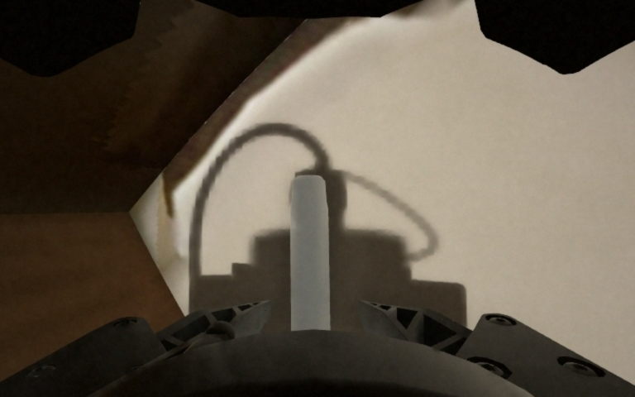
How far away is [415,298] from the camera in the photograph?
0.13 metres

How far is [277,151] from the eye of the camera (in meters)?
0.15

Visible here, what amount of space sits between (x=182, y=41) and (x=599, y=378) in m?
0.15

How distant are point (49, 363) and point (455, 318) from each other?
14.6cm

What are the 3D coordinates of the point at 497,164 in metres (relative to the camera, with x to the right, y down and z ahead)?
(0.092, -0.018, 0.131)

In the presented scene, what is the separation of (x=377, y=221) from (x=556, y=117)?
4.08 inches

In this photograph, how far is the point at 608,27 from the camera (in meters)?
0.01

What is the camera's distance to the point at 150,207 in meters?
0.16

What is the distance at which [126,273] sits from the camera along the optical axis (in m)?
0.13

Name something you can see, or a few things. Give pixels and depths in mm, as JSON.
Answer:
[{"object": "light grey tube", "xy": [317, 317], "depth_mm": 113}]

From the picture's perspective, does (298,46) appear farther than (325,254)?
Yes

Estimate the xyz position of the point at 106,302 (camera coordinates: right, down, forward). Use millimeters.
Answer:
(-96, 47, 117)

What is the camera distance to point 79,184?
0.12m

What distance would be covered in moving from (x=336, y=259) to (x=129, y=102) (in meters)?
0.12

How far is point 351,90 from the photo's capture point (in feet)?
0.48

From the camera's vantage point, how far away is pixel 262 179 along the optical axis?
0.486ft

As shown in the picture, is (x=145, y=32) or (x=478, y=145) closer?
(x=145, y=32)
